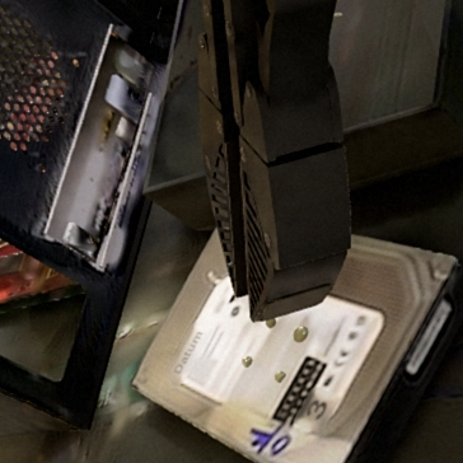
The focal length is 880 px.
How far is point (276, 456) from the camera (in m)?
0.334
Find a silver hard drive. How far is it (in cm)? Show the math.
Position in the image: (375, 297)
Endpoints: (240, 453), (360, 235)
Apparent size = √((360 - 240)² + (453 - 235)²) = 249 px
Actual size ≈ 9.9 cm
Distance = focal length × actual size / apparent size = 880 × 9.9 / 249 = 35.0 cm
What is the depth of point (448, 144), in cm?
34.3
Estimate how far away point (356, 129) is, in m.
0.349
